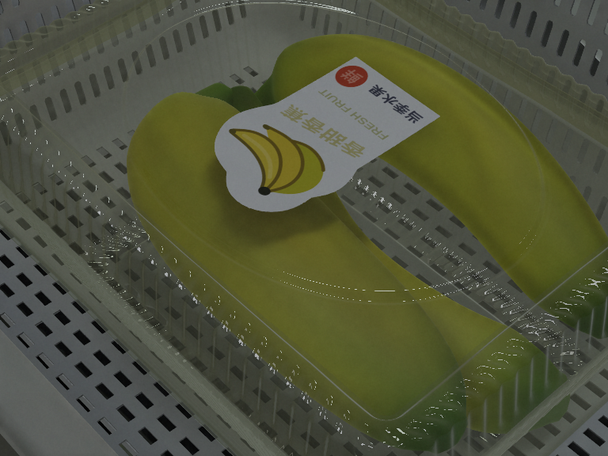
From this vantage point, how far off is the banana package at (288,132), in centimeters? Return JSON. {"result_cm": 37.1}
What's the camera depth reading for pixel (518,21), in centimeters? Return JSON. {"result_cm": 44.9}
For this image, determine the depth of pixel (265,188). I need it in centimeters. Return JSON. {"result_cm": 35.4}
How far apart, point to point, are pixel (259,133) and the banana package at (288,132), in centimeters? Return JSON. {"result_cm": 0.9}
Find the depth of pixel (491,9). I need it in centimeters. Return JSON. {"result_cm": 45.7}
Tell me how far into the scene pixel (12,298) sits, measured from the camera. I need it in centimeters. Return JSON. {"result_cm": 44.2}
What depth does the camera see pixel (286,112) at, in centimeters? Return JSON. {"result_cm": 37.7}
